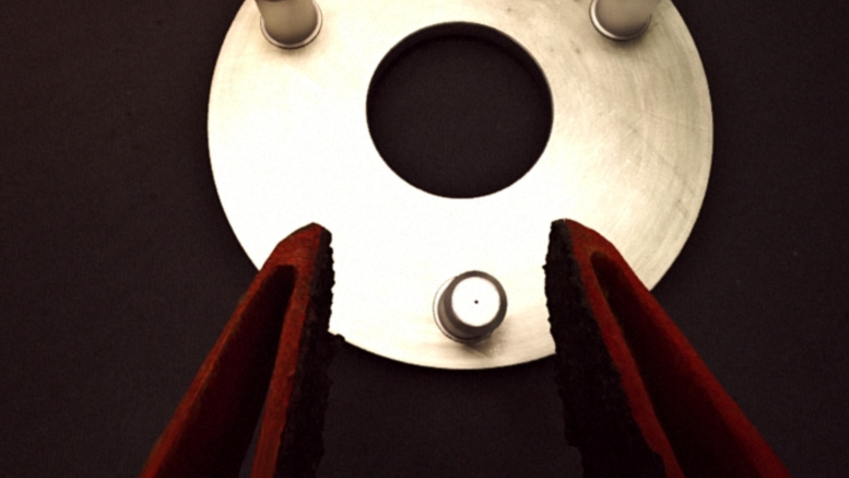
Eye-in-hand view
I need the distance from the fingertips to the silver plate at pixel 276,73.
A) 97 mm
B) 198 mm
A

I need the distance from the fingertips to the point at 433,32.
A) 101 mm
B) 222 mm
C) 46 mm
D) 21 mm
A

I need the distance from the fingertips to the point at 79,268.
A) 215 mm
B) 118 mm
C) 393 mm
B

